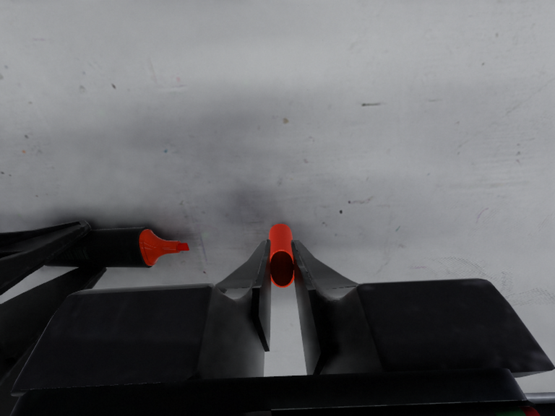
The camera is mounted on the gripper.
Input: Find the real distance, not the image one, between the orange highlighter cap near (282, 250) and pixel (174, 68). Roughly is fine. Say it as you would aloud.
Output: eleven centimetres
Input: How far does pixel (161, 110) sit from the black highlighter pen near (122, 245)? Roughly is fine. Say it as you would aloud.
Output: nine centimetres
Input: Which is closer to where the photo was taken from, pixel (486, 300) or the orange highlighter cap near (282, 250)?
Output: pixel (486, 300)
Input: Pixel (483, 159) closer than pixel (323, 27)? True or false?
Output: false
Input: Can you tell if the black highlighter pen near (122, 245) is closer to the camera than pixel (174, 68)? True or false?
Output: false
